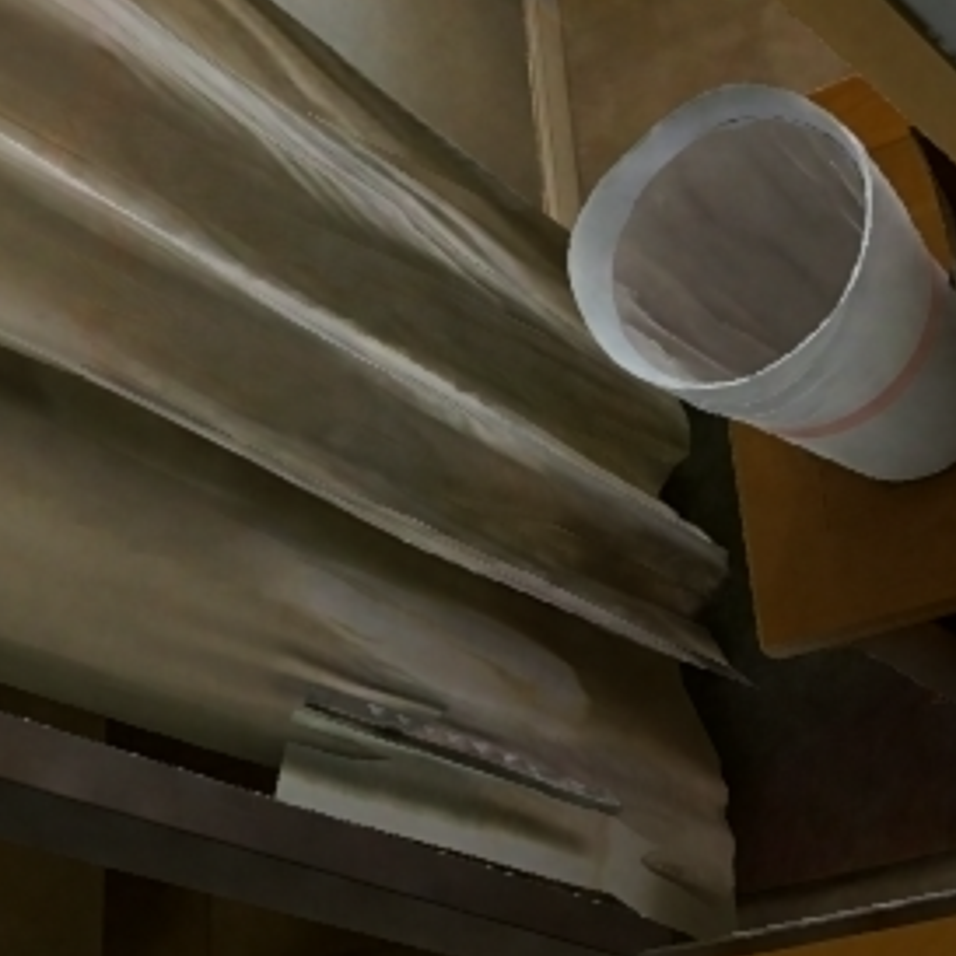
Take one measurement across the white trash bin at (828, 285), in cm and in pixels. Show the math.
Physical size ≈ 20.7 cm
Edge pixels: (693, 405), (899, 199)
Size in pixels = √((899 − 693)² + (405 − 199)²) = 291 px
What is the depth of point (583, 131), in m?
3.280
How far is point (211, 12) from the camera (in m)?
2.245
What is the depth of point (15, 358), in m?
1.838
